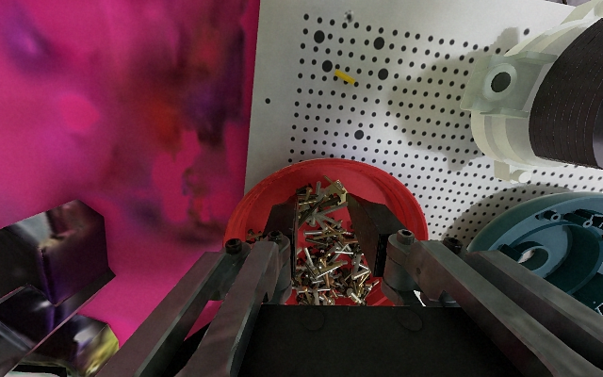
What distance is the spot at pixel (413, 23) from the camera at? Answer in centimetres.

10.9 cm

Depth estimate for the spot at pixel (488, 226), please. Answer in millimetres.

137 mm

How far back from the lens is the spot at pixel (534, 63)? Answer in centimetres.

7.6 cm

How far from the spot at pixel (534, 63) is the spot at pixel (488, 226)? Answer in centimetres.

10.4 cm

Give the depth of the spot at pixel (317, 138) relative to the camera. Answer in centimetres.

13.0 cm

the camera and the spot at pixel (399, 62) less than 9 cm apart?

nope

